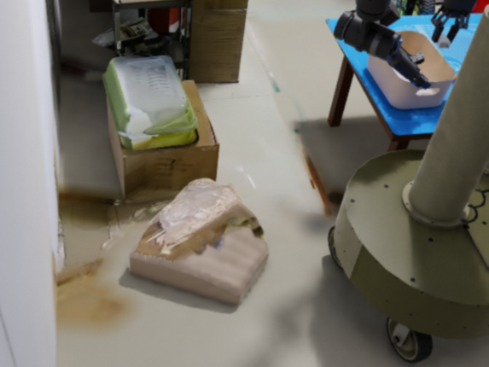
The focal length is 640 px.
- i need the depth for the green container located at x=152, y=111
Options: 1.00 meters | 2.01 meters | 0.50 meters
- 2.01 meters
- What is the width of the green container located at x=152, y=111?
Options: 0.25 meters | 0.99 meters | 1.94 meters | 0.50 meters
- 0.25 meters
